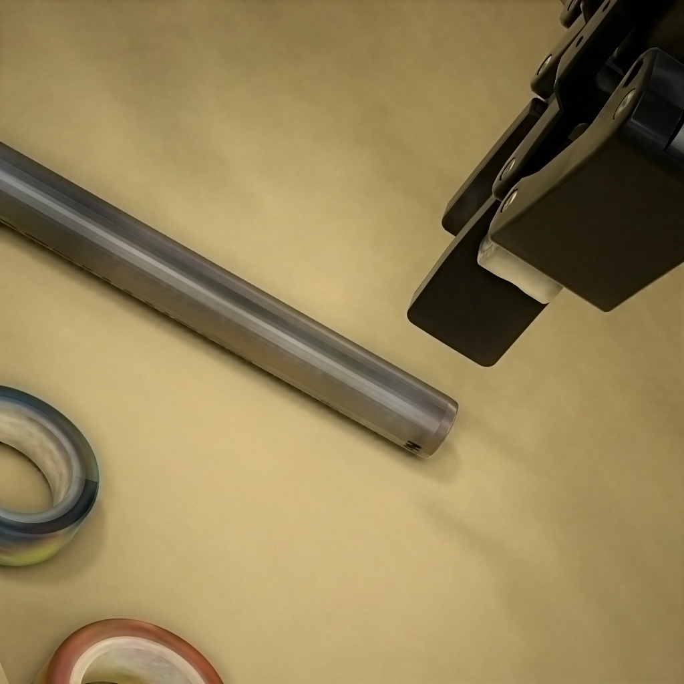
**Question:** depth from camera for the small blue tape roll at (47, 435)
[A] 42.4 cm [B] 60.3 cm [C] 29.7 cm [D] 85.8 cm
**Answer:** A

**Question:** At what distance from the camera does point (184, 523) appear?
[A] 4.1 cm [B] 9.1 cm [C] 20.0 cm [D] 43.9 cm
**Answer:** D

**Question:** Please tell me the depth of point (294, 15) as seen from the camera.
[A] 356.9 cm [B] 57.8 cm [C] 194.5 cm [D] 106.0 cm
**Answer:** B

